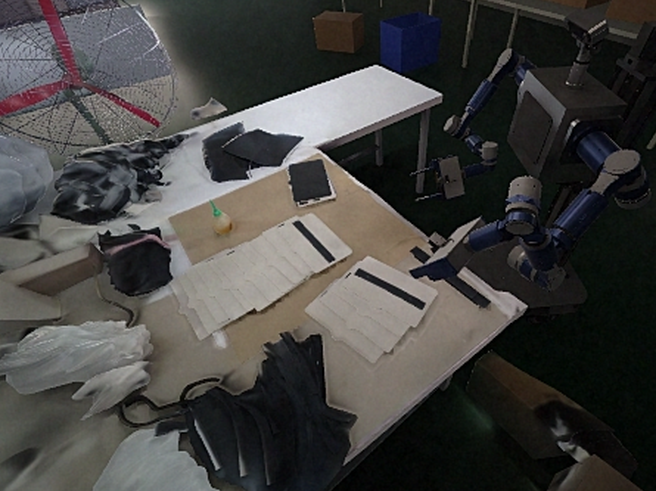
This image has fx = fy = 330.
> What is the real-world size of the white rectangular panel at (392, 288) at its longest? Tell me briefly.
About 0.9 ft, I think.
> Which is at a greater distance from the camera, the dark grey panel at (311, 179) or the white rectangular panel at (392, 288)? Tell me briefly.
I'd go with the dark grey panel.
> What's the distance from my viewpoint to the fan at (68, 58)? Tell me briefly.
I'd say 4.6 ft.
